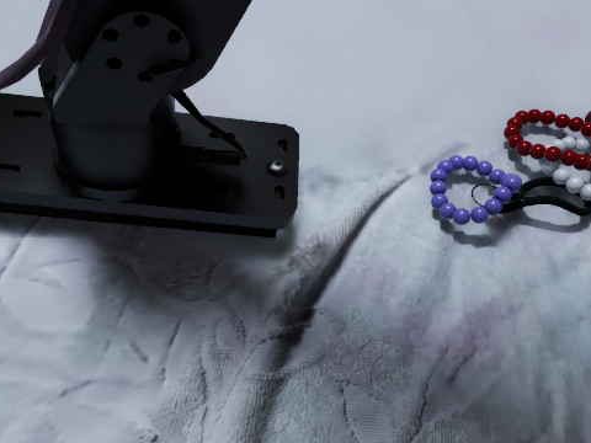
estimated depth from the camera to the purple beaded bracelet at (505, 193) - 35.8 centimeters.
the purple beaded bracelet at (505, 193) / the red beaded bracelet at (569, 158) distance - 6.1 centimeters.
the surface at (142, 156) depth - 30.9 centimeters.
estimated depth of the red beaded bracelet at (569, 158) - 38.7 centimeters.
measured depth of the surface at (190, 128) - 36.0 centimeters.
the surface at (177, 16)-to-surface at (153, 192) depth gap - 9.2 centimeters.
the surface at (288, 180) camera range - 34.7 centimeters.
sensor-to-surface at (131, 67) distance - 24.7 centimeters.
